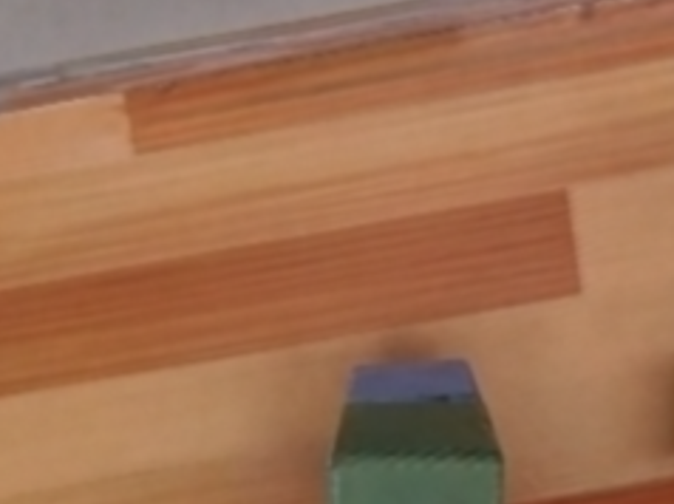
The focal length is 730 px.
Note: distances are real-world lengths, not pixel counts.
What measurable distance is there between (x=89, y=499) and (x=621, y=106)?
0.192 meters

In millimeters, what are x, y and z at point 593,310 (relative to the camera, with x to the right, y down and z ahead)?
(74, 17, 204)

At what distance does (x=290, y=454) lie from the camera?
0.216 metres

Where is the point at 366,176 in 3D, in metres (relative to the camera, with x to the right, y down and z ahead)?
(0.009, -0.021, 0.204)

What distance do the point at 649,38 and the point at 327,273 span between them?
110 mm

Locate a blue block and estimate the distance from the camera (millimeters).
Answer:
(431,378), 163 millimeters

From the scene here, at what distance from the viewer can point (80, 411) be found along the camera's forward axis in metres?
0.219

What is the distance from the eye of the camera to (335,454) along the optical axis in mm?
124

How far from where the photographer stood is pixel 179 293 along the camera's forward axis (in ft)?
0.697

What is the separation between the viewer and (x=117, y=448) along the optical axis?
22.0 cm

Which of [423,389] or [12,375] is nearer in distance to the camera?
[423,389]

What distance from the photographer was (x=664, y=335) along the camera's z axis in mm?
203

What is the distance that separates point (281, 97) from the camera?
0.668ft

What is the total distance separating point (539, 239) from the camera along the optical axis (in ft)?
0.665

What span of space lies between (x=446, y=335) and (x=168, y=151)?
94mm

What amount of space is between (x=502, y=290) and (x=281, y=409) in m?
0.073
